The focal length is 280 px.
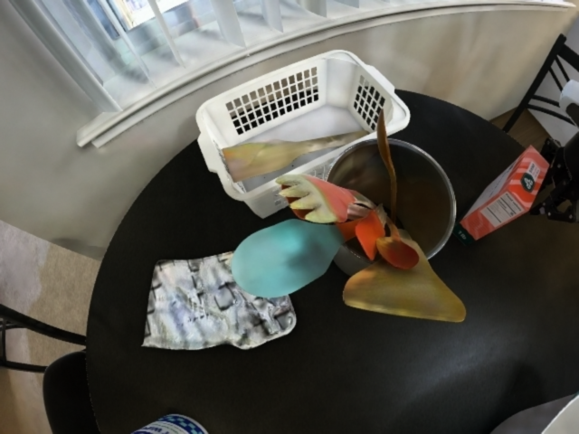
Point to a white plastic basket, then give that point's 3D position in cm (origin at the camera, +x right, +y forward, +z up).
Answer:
(343, 80), at (9.5, 44.9, 24.1)

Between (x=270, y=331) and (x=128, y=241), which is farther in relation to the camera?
(x=128, y=241)

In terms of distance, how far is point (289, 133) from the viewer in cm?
49.5

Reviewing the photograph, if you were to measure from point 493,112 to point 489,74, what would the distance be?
21.13 inches

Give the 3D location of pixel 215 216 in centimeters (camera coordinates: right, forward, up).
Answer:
(-12.3, 45.4, 0.1)

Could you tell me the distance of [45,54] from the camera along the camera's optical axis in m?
0.247

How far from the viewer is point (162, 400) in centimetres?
35.1

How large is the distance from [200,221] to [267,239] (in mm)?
280

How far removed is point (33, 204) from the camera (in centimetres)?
45.3

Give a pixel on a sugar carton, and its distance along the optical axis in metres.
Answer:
(521, 183), 0.248 metres

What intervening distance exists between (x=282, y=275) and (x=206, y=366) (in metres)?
0.279

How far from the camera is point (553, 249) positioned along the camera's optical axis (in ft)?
1.192

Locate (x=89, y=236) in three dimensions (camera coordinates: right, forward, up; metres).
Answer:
(-0.579, 0.662, -0.056)

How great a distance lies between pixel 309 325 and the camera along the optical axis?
379mm

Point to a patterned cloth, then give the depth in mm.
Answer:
(185, 297), 399 mm

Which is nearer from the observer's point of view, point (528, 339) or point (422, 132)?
point (528, 339)

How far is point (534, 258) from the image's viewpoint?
365mm

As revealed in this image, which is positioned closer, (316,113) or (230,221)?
(230,221)

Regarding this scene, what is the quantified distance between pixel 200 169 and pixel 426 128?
0.436 m

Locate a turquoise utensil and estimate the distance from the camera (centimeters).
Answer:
(293, 241), 21.5 centimeters

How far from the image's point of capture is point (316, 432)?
1.047 ft

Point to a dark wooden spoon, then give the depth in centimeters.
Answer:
[384, 155], 26.6 centimeters
